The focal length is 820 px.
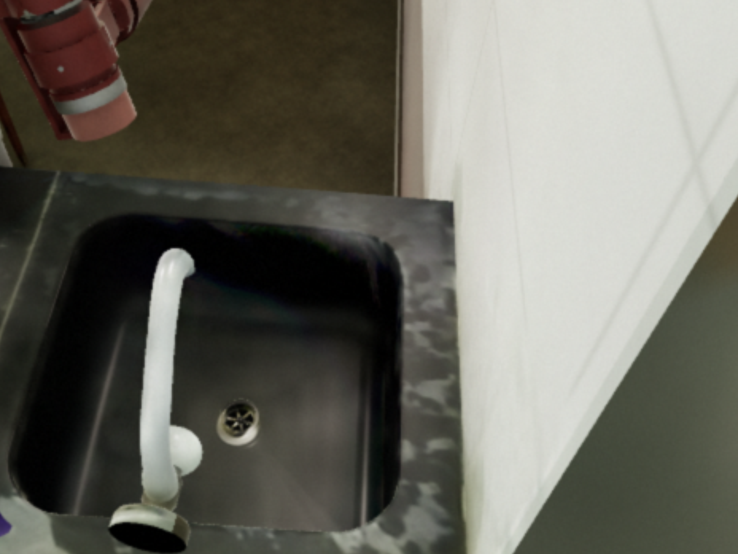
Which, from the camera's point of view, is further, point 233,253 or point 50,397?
point 233,253

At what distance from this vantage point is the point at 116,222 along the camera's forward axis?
3.821ft

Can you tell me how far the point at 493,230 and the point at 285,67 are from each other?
195.4 cm

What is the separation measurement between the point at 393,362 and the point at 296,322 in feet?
0.764

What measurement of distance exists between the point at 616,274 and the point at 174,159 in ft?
6.749

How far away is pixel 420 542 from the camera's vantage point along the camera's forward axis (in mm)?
898

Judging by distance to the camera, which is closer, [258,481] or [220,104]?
[258,481]

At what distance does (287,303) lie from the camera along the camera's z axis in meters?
1.299

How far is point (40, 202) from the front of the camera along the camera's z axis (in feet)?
3.805

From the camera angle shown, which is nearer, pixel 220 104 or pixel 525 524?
pixel 525 524

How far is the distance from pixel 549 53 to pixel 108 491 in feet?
2.620

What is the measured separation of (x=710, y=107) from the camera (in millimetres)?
392

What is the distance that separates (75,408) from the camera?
1.146 m

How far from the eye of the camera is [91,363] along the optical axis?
1200 millimetres

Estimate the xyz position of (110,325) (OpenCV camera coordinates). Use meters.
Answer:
(-0.397, 0.075, 1.257)

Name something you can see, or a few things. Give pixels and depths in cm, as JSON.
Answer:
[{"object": "white faucet", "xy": [151, 530], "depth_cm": 70.0}]

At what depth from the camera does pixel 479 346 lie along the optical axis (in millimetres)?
923

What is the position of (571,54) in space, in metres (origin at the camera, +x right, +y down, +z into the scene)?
(0.155, -0.170, 0.642)
